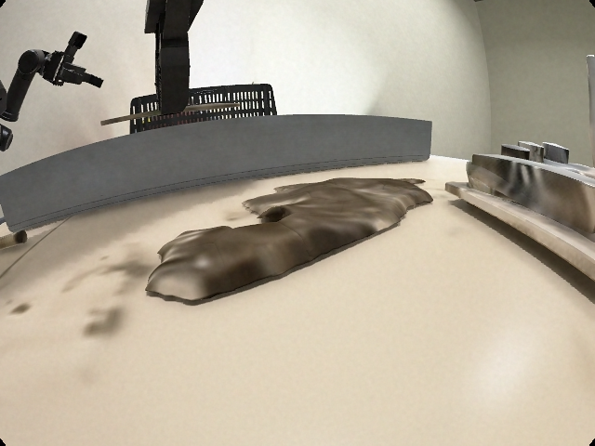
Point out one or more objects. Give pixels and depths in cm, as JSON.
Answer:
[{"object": "thin metal rod", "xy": [122, 119], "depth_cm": 18.4}]

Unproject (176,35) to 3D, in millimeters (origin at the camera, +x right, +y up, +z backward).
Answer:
(-111, 172, -169)

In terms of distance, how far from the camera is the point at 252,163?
6.64 inches

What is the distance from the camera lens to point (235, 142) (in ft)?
0.520

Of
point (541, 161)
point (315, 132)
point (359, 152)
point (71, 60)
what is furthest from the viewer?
point (71, 60)

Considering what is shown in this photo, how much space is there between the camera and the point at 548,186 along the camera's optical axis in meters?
0.048

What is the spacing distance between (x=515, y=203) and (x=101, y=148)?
0.207 meters

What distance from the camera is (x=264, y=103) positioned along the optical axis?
45.8cm

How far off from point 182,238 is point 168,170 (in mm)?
103

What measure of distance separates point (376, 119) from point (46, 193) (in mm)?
262

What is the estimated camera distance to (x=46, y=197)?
11.0cm

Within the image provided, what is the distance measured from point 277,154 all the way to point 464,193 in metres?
0.127

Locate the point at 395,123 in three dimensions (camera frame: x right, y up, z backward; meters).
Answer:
(0.090, 0.092, -0.209)

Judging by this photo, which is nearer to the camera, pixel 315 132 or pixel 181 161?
pixel 181 161

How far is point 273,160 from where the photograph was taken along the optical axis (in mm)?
174

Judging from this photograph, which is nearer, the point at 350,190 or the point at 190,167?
the point at 350,190

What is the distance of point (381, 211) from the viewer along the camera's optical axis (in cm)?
7.5

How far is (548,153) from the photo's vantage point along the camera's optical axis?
3.37 inches
